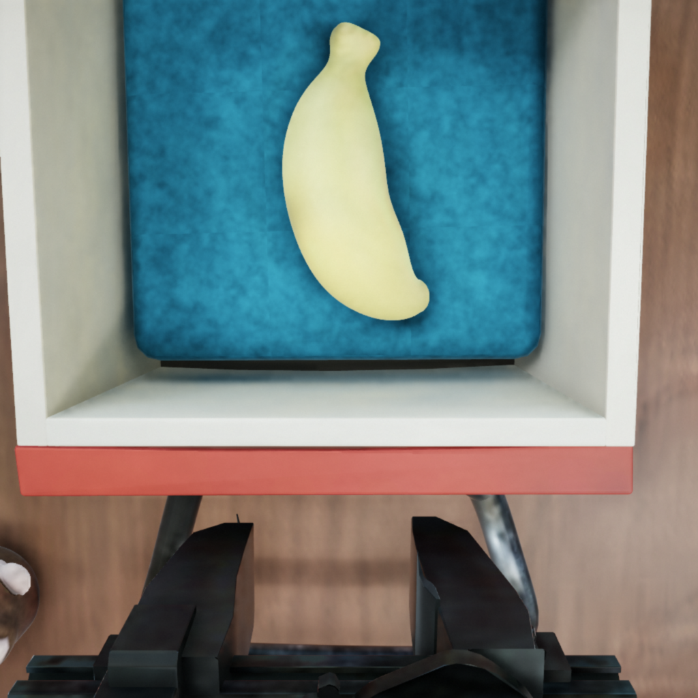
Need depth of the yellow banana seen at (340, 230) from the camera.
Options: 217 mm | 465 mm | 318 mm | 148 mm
148 mm
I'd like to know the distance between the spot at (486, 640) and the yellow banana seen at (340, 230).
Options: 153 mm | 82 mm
82 mm
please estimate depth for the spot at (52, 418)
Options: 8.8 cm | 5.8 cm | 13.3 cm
13.3 cm
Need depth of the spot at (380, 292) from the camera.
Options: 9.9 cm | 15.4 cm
15.4 cm
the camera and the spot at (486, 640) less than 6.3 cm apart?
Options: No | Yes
No
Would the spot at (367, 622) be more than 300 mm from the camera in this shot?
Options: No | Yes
No
